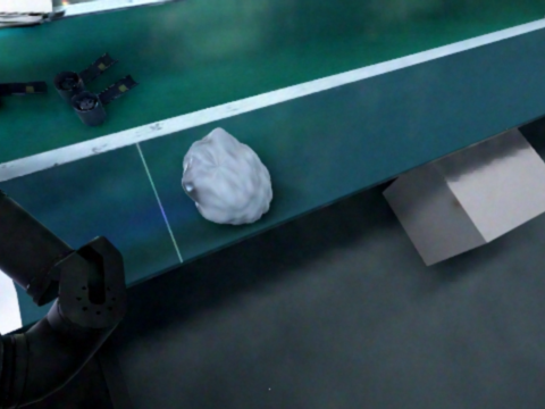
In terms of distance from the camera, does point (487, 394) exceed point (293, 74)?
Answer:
yes
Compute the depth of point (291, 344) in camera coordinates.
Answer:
~141.5 centimeters
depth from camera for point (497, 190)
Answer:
~137.1 centimeters
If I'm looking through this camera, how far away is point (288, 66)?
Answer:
~103.2 centimeters
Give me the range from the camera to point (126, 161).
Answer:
~82.7 centimeters
